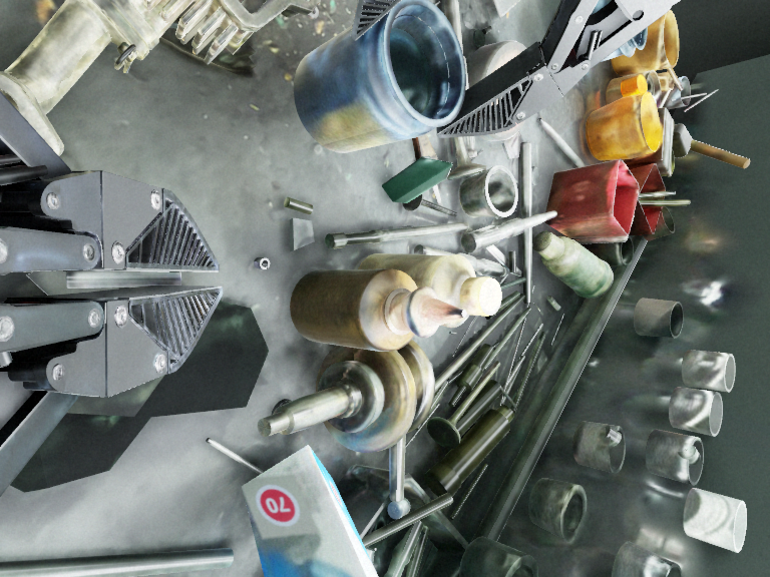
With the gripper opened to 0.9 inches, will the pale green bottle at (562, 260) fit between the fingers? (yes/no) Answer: No
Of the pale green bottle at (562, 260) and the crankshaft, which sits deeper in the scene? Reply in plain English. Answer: The pale green bottle, by depth.
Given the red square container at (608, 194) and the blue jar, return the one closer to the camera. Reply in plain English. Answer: The blue jar is closest.
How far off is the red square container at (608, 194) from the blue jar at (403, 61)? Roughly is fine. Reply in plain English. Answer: Close to 14 inches.
